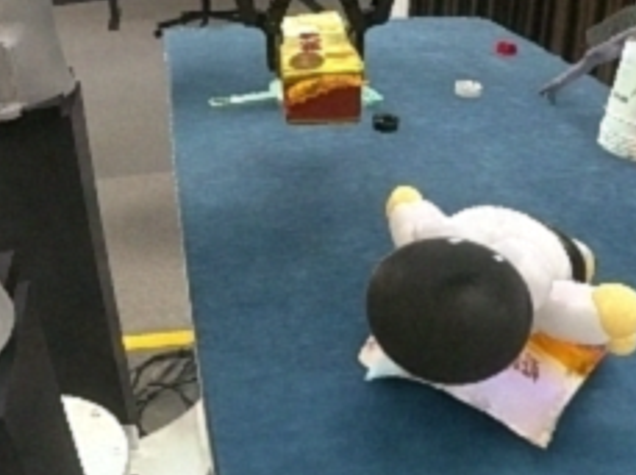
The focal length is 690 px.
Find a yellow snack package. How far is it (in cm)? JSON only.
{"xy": [323, 51], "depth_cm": 47.8}
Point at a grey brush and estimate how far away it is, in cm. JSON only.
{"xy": [609, 34], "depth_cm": 64.0}
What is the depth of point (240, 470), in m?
0.329
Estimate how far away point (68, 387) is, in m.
0.998
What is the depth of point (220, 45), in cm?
100.3
